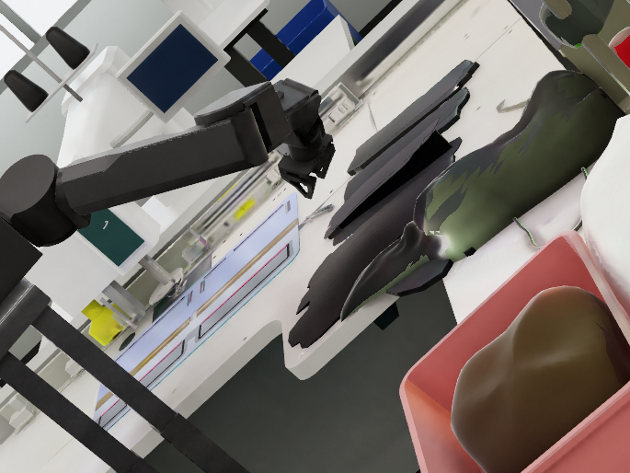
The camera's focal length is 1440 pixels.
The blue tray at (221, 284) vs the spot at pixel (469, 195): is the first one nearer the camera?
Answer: no
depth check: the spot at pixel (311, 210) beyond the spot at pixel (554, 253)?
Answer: yes
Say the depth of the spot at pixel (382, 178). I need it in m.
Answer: Somewhere near 2.68 m.
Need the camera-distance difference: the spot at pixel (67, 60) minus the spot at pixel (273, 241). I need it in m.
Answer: 0.66 m farther.
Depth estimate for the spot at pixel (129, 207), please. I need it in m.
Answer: Depth: 3.23 m.
